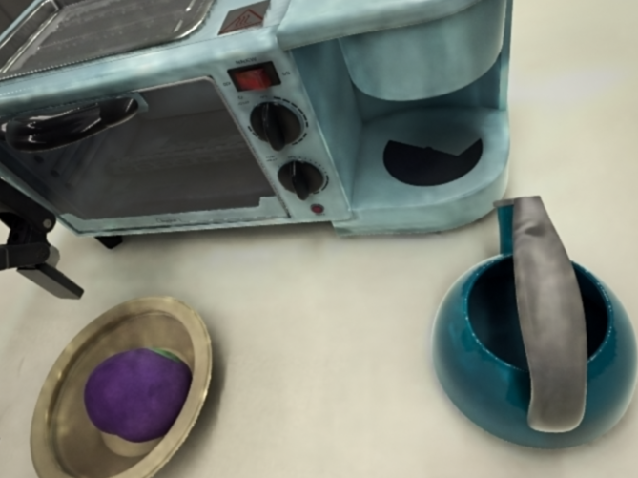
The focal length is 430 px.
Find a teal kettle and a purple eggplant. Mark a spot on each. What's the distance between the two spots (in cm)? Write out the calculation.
Teal kettle: at (496, 342), depth ~ 31.1 cm
Purple eggplant: at (149, 401), depth ~ 30.0 cm
Gap in the image plane ~ 24.7 cm
Depth gap = 31.1 - 30.0 = 1.1 cm
Total distance = sqrt(gap in the image plane**2 + depth gap**2) = sqrt(24.7**2 + 1.1**2) = 24.7 cm
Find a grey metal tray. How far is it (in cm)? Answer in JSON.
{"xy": [92, 17], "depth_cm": 38.7}
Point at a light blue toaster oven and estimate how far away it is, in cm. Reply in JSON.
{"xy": [348, 2], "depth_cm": 23.6}
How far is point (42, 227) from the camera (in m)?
0.256
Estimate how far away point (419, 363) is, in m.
0.319
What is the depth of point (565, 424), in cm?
20.8
